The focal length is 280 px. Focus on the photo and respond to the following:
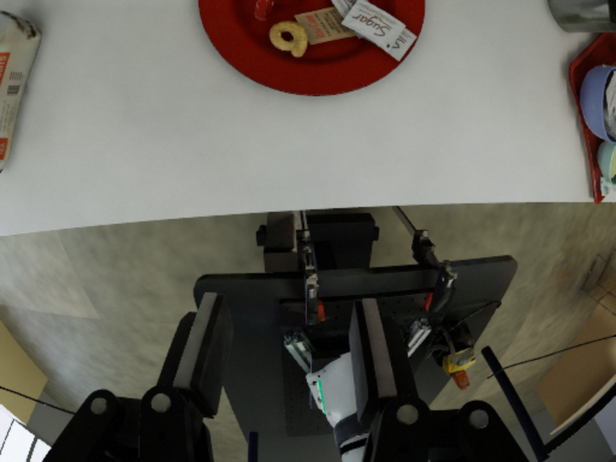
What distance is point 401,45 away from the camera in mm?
253

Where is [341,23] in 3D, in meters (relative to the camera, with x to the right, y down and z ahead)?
(0.037, -0.235, 0.253)

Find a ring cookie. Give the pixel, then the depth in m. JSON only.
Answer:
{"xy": [298, 41], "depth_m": 0.248}

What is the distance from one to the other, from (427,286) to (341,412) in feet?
0.819

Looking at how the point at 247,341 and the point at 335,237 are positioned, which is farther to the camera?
the point at 335,237

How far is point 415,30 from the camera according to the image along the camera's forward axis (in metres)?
0.247

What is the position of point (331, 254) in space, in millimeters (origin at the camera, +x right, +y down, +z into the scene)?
(97, 97, 1140)

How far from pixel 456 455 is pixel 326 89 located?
317 mm

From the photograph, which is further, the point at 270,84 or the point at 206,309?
the point at 270,84

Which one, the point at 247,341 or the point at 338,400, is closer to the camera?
the point at 338,400

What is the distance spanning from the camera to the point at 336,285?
418 mm

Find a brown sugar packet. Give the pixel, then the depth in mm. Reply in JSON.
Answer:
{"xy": [329, 24], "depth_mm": 253}

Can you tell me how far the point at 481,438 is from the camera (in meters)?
0.043

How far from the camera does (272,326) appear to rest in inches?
17.83

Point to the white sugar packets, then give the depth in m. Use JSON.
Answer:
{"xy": [362, 18], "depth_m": 0.237}

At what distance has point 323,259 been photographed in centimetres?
111.0

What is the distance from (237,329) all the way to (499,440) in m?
0.459

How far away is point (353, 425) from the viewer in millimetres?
325

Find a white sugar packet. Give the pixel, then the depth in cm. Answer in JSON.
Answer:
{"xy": [401, 41], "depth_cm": 25.1}

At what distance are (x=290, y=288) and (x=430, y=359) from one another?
1.320ft

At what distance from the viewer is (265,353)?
489 mm
